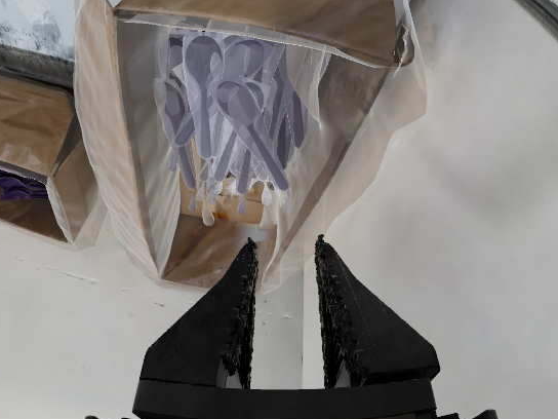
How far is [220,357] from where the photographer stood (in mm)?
72

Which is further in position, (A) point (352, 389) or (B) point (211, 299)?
(B) point (211, 299)

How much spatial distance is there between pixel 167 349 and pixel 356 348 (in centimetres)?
4.6

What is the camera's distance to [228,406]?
62 mm

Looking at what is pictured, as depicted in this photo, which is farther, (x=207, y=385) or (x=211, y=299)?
(x=211, y=299)

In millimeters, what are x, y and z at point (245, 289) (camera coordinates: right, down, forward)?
(-11, 26, 106)

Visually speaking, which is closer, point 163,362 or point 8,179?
point 163,362

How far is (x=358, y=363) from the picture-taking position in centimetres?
7.3

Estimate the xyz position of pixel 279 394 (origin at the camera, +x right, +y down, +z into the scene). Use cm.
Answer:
(0.0, 4.1, 6.4)

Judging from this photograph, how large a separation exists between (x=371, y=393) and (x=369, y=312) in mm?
28

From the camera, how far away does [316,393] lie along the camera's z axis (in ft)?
0.211

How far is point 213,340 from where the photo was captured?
78 mm

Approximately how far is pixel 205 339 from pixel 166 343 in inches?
0.40

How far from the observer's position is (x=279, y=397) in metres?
0.064

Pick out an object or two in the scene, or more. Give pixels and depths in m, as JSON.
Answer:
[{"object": "wrapped spoon", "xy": [249, 127], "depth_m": 0.302}]

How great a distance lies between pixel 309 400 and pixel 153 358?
38mm

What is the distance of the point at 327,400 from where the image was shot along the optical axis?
0.207ft

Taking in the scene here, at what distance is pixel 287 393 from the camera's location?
6.4 centimetres
